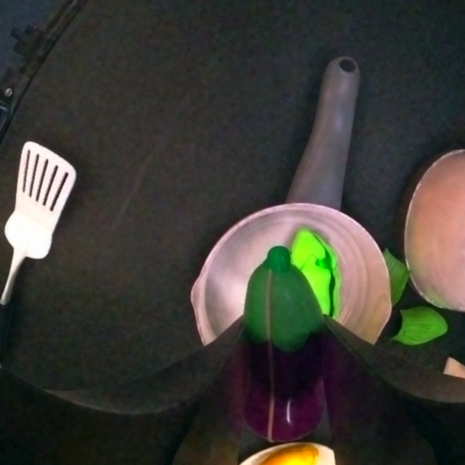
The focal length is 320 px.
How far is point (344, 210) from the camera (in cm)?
20.6
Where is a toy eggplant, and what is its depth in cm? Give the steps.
Location: (297, 408)
Edge pixels: (247, 344), (322, 344)
Apparent span = 322 − 247 = 75 px
True span ≈ 2.6 cm
Distance = focal length × true span ÷ apparent span = 320 × 2.6 ÷ 75 = 11.1 cm
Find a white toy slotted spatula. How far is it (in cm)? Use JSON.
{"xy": [39, 228], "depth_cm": 16.5}
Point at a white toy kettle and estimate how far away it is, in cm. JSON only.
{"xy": [456, 265], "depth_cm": 17.1}
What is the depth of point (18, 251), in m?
0.16
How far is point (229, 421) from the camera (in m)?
0.07
